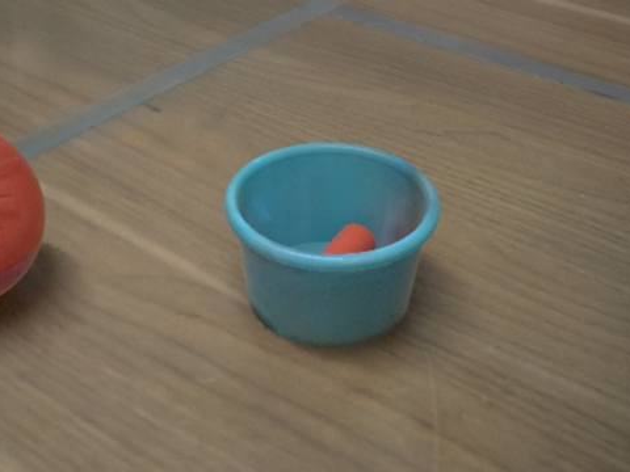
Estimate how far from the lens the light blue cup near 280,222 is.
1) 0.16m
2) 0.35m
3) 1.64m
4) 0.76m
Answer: 2
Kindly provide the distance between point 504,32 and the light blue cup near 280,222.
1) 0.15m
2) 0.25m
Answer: 2
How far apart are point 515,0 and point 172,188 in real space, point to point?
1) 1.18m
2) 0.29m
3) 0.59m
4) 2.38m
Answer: 2
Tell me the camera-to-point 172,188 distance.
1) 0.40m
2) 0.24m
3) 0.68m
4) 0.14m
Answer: 1
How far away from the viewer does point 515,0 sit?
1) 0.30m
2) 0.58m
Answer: 2
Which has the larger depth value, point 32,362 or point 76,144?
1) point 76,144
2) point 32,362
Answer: 1
